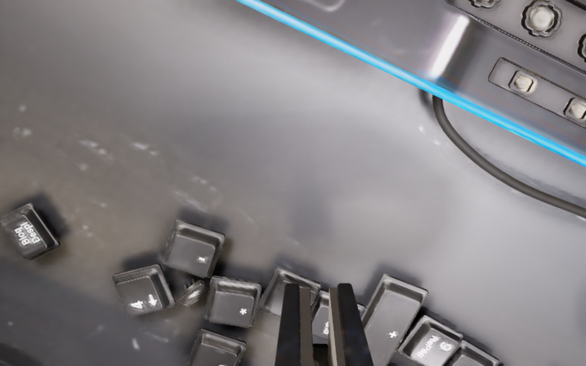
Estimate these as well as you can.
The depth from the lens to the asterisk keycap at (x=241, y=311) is 23.0 cm.
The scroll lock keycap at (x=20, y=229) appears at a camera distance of 21.9 cm.
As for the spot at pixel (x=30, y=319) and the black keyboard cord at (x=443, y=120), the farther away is the spot at pixel (x=30, y=319).
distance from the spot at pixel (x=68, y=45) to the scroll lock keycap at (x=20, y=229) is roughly 6.3 cm
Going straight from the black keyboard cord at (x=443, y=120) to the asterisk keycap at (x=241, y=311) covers 9.5 cm.
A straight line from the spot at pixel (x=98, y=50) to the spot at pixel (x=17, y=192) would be 5.8 cm long.
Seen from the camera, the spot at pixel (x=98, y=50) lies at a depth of 20.7 cm.
